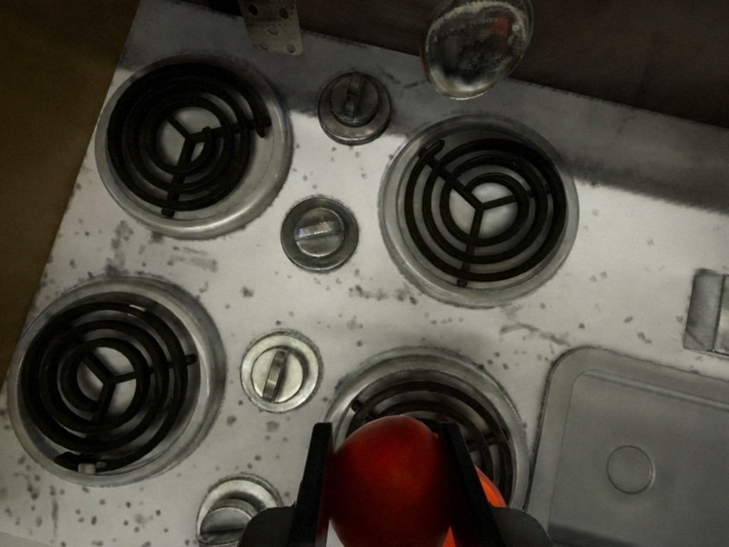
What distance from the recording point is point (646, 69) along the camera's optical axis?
0.584ft

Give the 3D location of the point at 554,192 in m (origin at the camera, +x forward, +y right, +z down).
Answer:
(0.183, 0.123, -0.052)

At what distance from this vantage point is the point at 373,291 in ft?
0.635

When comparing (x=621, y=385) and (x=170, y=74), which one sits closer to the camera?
(x=170, y=74)

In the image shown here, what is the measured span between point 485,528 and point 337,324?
134 millimetres

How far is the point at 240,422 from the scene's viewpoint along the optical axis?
0.187m

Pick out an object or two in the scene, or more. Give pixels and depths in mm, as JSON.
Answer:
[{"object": "hanging utensil", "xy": [455, 35], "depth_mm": 126}, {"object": "red tomato", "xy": [374, 476], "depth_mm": 82}, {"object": "hanging spatula", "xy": [275, 44], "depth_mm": 146}, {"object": "hob knob", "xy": [280, 375], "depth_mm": 173}]

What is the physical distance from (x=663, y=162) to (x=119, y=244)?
15.22 inches

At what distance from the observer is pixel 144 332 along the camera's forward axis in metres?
0.176

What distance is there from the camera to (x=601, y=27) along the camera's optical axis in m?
0.162

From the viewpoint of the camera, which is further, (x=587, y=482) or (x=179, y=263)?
(x=587, y=482)

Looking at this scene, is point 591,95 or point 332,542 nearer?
point 332,542

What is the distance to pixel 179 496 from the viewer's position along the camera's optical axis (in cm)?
18.3

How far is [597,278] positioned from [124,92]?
1.128 ft

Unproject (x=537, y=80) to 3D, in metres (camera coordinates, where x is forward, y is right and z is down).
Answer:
(0.205, 0.125, -0.139)

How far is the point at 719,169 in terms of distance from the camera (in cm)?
19.9

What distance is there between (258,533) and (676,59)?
0.991 feet

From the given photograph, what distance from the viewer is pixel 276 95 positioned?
20.3 centimetres
